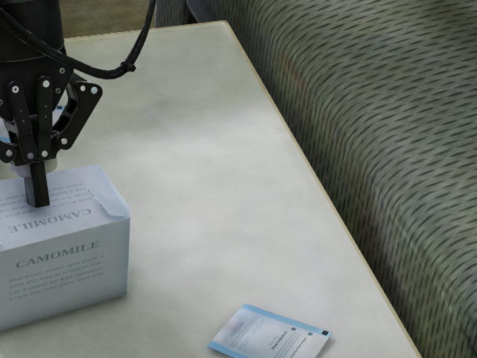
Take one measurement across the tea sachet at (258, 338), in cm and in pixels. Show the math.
Actual size ≈ 8.2 cm
Endpoints: (222, 326), (315, 357)
Apparent size = sqrt((315 - 222)^2 + (357 - 326)^2) = 98 px
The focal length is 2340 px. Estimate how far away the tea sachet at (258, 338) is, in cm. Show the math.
Distance from the camera = focal length * actual size / apparent size = 2340 * 8.2 / 98 = 195.8 cm
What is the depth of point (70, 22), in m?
3.156
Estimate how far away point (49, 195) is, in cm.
192.5
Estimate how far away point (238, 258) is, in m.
2.019
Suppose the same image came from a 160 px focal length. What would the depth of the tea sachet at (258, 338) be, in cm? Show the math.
Distance from the camera = focal length * actual size / apparent size = 160 * 8.2 / 98 = 13.4 cm
